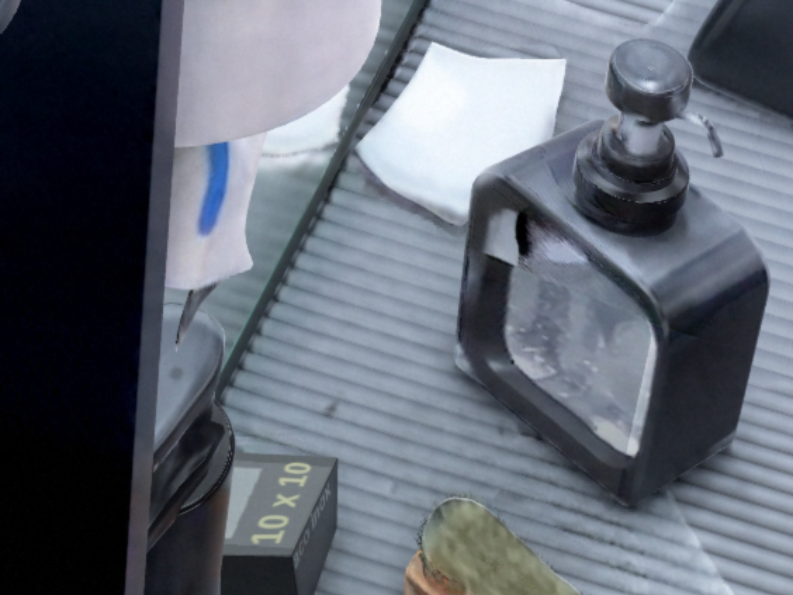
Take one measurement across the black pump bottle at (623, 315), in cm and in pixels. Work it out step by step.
Real span ≈ 13.5 cm
Endpoints: (472, 187), (740, 414)
Span in pixels = √((740 − 472)² + (414 − 187)²) = 351 px
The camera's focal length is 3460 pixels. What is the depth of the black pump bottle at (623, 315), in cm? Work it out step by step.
Depth = focal length × real span / span in pixels = 3460 × 13.5 / 351 = 133.1 cm
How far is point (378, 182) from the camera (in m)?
1.417
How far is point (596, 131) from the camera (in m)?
1.260
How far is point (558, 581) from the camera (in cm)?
122.5
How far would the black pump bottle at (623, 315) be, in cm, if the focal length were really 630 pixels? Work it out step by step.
Depth = focal length × real span / span in pixels = 630 × 13.5 / 351 = 24.2 cm
